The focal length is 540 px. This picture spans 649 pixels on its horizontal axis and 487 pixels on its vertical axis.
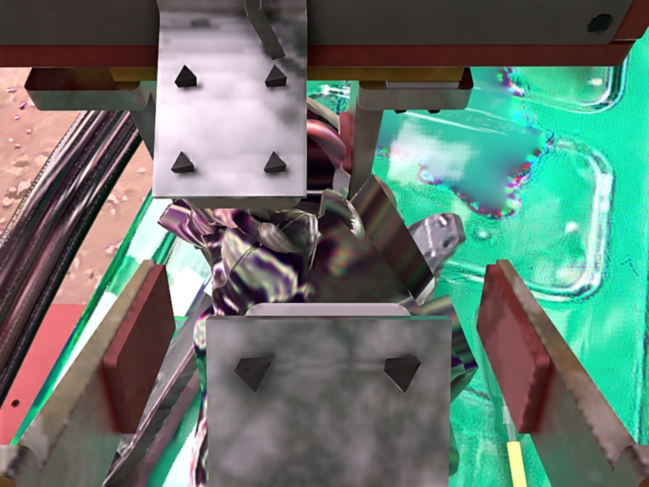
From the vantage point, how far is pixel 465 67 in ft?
0.408

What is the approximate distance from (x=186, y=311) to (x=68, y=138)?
156 mm

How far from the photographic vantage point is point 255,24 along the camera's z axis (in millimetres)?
93

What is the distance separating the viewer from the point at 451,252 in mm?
318

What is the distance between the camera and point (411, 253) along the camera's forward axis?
0.481 ft

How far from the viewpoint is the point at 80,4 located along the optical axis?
100 mm

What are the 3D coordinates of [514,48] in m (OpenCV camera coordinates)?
(0.038, -0.039, 0.108)

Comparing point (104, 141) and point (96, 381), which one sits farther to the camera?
point (104, 141)

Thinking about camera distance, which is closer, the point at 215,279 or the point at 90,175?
the point at 215,279

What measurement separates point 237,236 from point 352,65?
47mm

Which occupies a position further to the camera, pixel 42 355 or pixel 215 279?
pixel 42 355

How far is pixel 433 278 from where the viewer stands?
148 millimetres

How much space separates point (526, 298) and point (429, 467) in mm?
86

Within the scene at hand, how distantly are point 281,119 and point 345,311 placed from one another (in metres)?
0.042

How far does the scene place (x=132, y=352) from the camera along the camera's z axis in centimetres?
12.7

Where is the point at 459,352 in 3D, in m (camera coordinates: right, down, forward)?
(0.037, 0.030, 0.146)

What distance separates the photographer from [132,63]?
0.111 m
